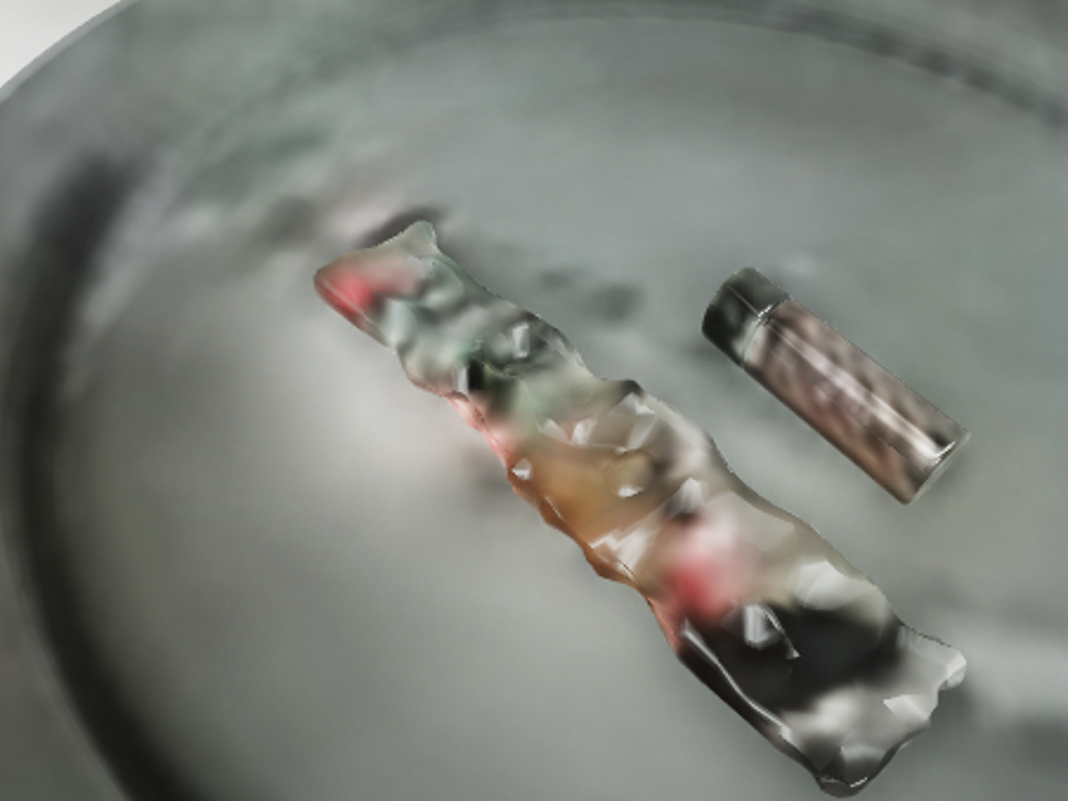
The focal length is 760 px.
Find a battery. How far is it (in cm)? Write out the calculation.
Pixel: (738, 320)
Opposite edges: (719, 288), (942, 474)
Apparent size = sqrt((942 - 719)^2 + (474 - 288)^2) = 290 px
True size ≈ 4.9 cm
Distance = focal length * true size / apparent size = 760 * 4.9 / 290 = 12.8 cm
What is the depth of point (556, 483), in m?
0.116
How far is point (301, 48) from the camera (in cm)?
18.0
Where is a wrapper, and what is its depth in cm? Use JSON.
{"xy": [702, 575], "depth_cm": 10.9}
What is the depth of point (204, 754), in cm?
9.6
